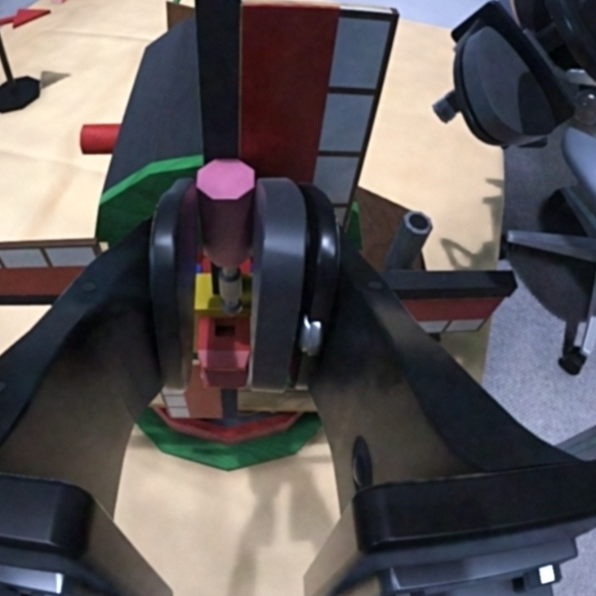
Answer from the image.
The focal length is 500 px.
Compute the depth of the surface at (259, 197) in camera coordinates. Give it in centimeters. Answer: It's roughly 9.4 cm from the lens.
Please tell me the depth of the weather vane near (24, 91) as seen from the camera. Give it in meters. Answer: The weather vane near (24, 91) sits about 0.482 m away.
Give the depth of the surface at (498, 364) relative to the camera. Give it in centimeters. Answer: It's roughly 120.1 cm from the lens.
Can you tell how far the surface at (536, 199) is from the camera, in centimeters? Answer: Approximately 155.0 cm.
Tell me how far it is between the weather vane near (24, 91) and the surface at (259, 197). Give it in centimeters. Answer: Best guess: 54.1 cm.
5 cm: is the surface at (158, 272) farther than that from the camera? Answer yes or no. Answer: Yes.
